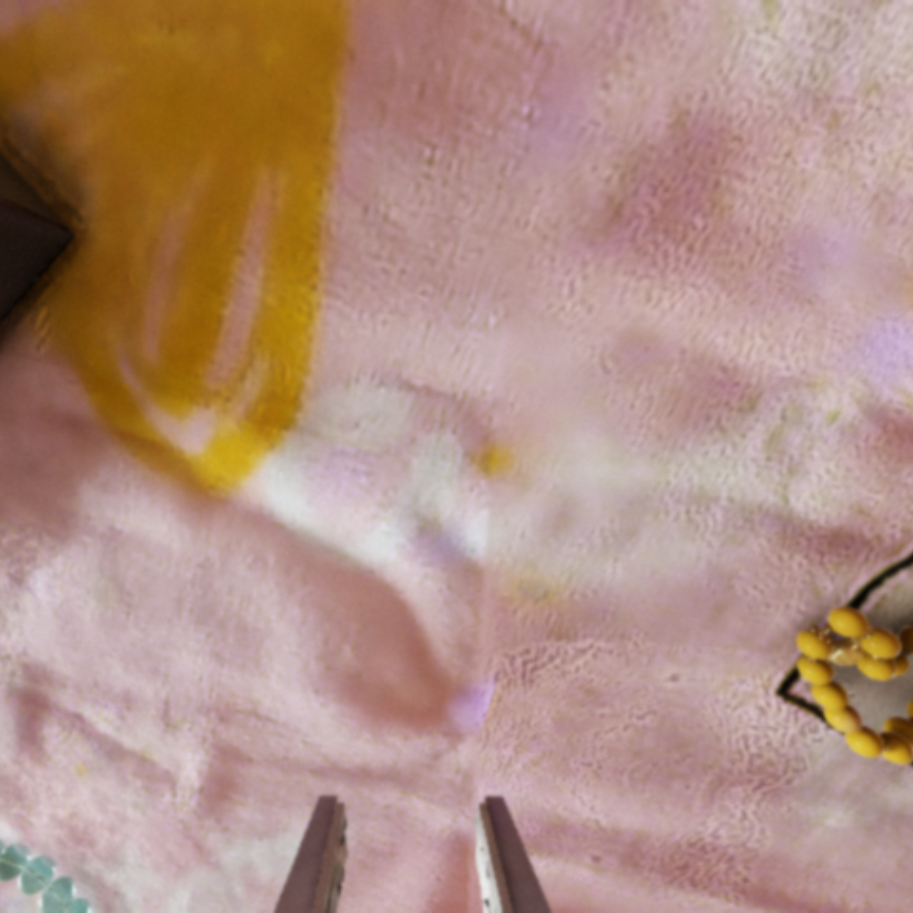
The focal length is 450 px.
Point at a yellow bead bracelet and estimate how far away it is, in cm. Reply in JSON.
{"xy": [891, 651], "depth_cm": 12.1}
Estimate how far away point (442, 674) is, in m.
0.14
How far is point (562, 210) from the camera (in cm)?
10.7
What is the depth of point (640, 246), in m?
0.11
